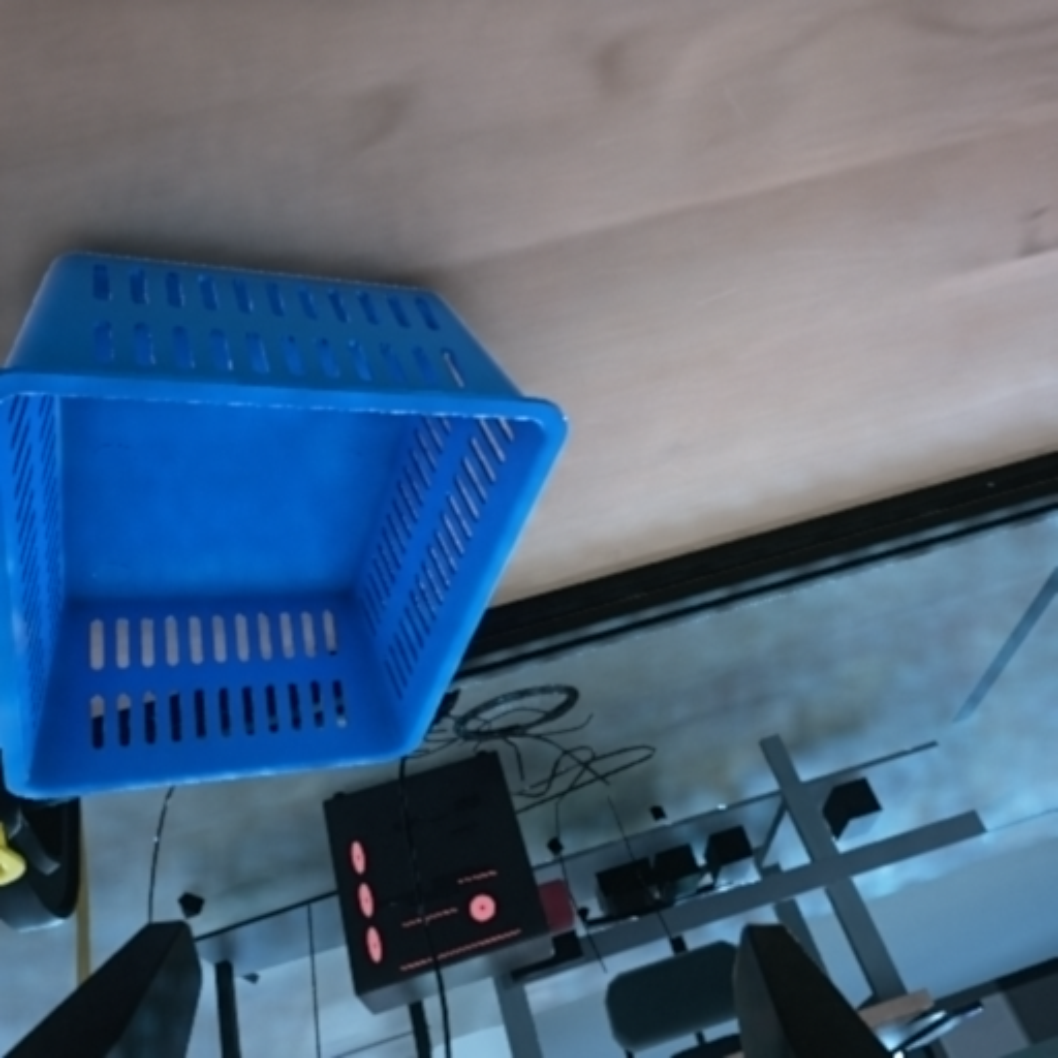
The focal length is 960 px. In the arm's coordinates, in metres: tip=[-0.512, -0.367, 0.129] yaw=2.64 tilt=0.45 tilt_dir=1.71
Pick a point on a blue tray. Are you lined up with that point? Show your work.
Blue tray: at (137, 424)
Where the gripper would land: (273, 118)
Error right in the picture ~ -0.051 m
Error up in the picture ~ -0.074 m
Picture right, in the arm's axes = (cos(yaw), sin(yaw)) = (cos(2.64), sin(2.64)) = (-0.877, 0.481)
Picture up, in the arm's axes = (-sin(yaw), cos(yaw)) = (-0.481, -0.877)
Move = error right * picture right + error up * picture up = -0.051 * (-0.877, 0.481) + (-0.074) * (-0.481, -0.877) = (0.080, 0.040) m
Goal = tip + move = (-0.512, -0.367) + (0.080, 0.040) = (-0.432, -0.327) m
Distance to move = sqrt(0.080**2 + 0.040**2) = 0.089 m
Lined up (within 0.02 m)? 0.089 >= 0.02, so no
